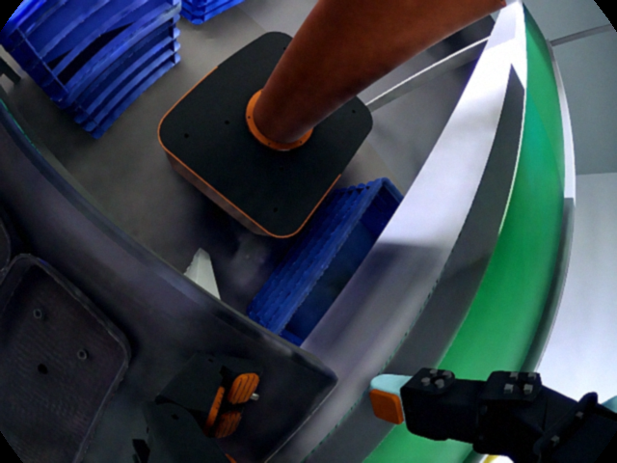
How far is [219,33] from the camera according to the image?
0.788 meters

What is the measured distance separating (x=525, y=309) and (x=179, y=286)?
49.7 centimetres

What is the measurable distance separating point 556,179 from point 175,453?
79.9cm

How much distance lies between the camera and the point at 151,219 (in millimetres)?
741

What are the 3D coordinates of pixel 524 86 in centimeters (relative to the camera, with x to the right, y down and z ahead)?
(36.6, -24.5, 26.5)

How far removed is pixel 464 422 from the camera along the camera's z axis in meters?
0.065

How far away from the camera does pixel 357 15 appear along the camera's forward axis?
20.7cm

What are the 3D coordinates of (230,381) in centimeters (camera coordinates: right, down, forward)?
(-3.5, 6.7, 9.6)

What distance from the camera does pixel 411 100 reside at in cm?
121.1

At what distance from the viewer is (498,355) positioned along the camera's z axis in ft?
0.900

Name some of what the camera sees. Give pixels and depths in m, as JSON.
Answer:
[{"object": "blue crate", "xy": [133, 57], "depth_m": 0.507}]

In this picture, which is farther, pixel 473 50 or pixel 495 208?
pixel 473 50

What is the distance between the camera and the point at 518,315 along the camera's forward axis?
0.970ft

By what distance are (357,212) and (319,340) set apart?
538 mm

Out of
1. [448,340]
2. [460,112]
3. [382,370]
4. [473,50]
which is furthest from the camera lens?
[473,50]

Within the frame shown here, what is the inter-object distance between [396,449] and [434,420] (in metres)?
0.209

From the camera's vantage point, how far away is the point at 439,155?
259 mm

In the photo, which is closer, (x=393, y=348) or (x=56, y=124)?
(x=393, y=348)
